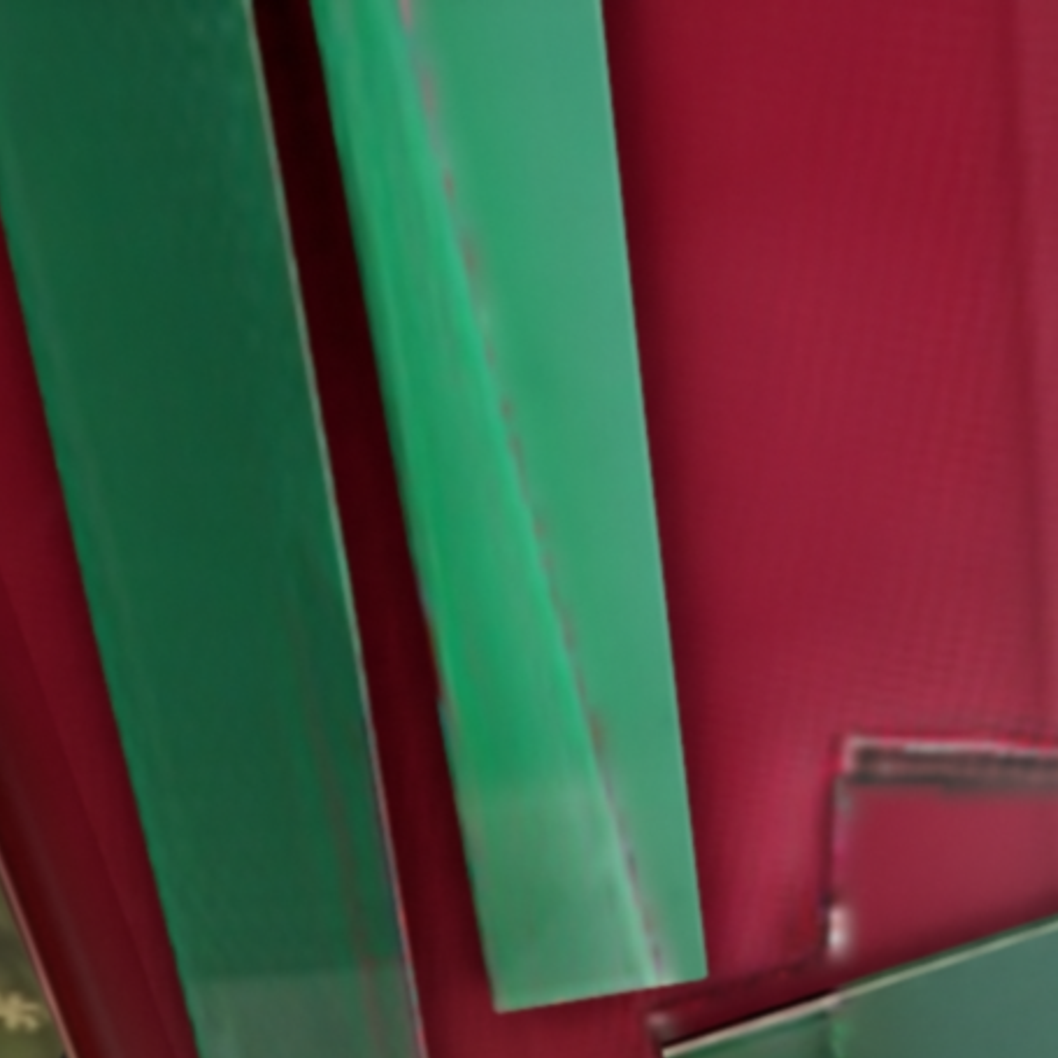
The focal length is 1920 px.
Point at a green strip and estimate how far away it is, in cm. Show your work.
Pixel: (145, 291)
Edges: (81, 577), (341, 533)
Span in pixels = sqrt((341 - 81)**2 + (577 - 533)**2) = 264 px
Actual span ~ 1.7 cm
Distance from the camera = focal length * actual span / span in pixels = 1920 * 1.7 / 264 = 12.4 cm
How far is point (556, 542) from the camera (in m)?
0.121
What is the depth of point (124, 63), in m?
0.108
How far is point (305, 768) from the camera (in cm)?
13.0
